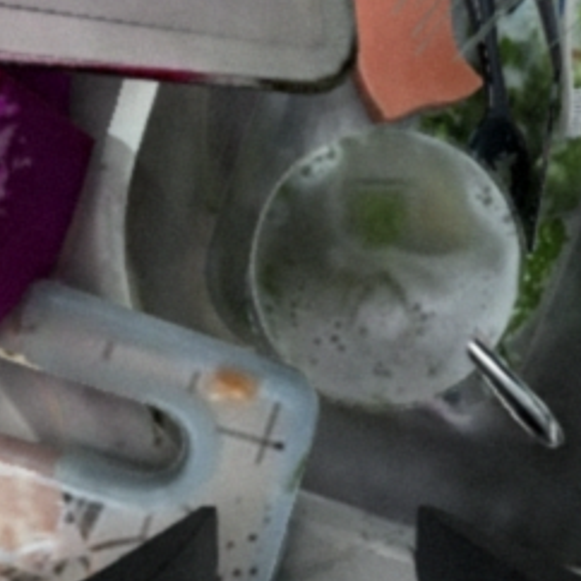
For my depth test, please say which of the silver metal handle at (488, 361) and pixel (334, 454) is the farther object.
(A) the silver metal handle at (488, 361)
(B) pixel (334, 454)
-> (A)
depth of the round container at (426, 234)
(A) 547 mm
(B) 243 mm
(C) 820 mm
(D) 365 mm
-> (B)
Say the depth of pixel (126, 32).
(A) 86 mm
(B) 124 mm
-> (A)
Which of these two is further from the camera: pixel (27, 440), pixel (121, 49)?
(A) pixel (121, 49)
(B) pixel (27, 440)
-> (B)
